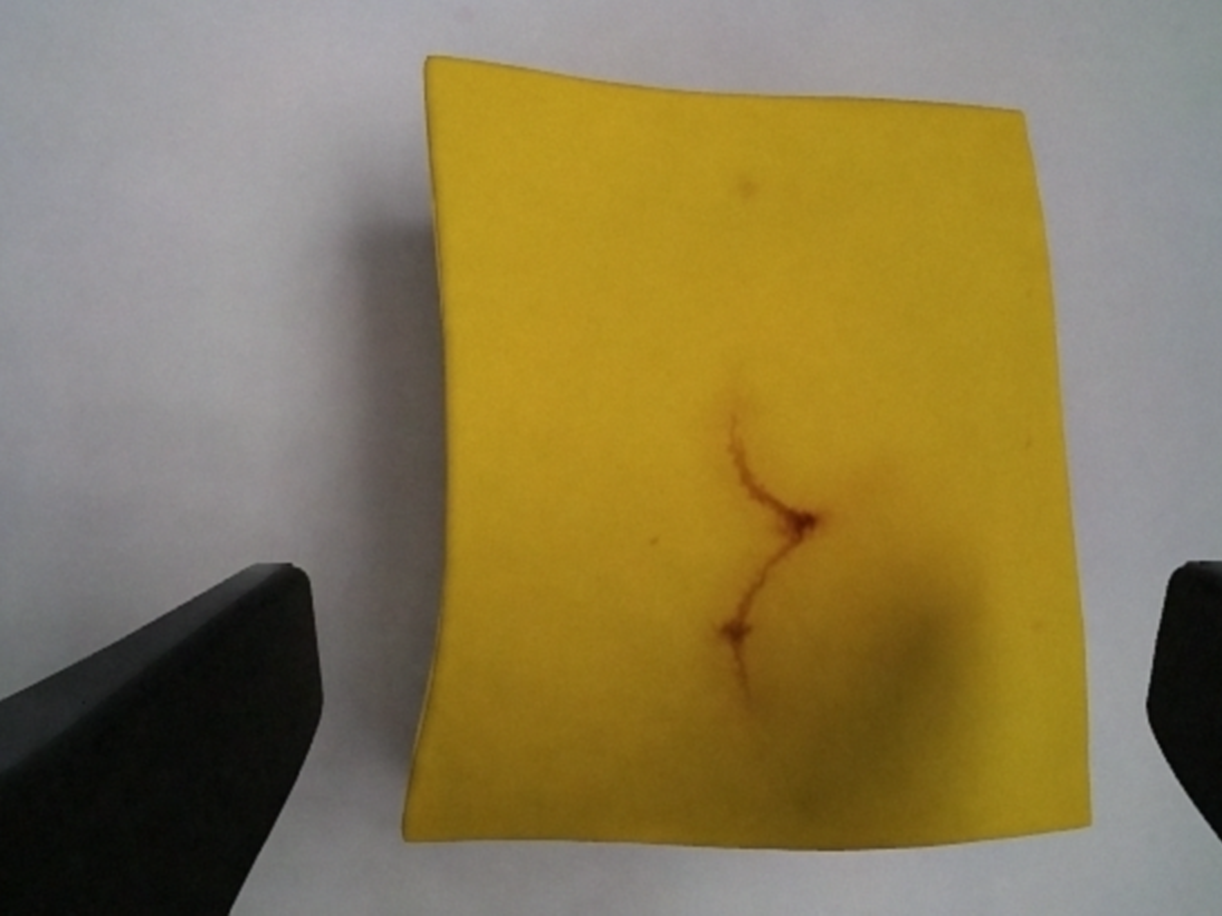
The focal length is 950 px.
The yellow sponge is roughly 4 inches across.
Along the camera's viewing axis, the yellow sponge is 5 inches out.
